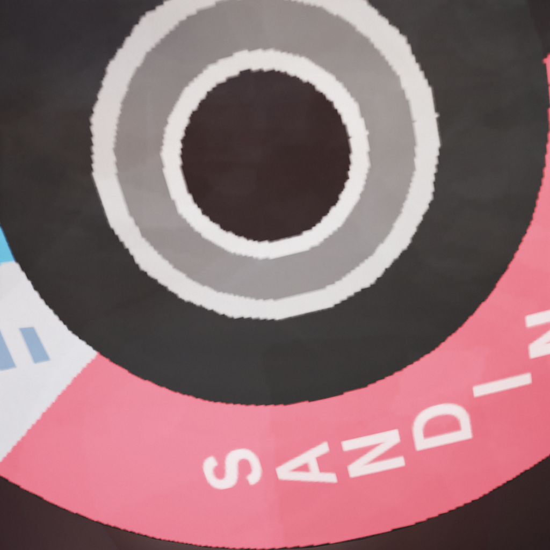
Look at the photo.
Input: Give me the depth of the point at (178, 307).
A) 378mm
B) 112mm
C) 206mm
D) 61mm
Output: D
Input: I'd like to know the distance between the point at (232, 361) and the point at (377, 348).
Output: 14mm
Input: Report the depth value at the point at (377, 348).
A) 37mm
B) 63mm
Output: B
Input: Find the depth of the point at (440, 492).
A) 479mm
B) 74mm
C) 137mm
D) 256mm
Output: B
Input: Does the point at (229, 332) lie beyond 100mm of the camera?
A) Yes
B) No
Output: B
Input: Distance of the point at (448, 312) from the lens?
A) 62mm
B) 100mm
C) 39mm
D) 161mm
Output: A
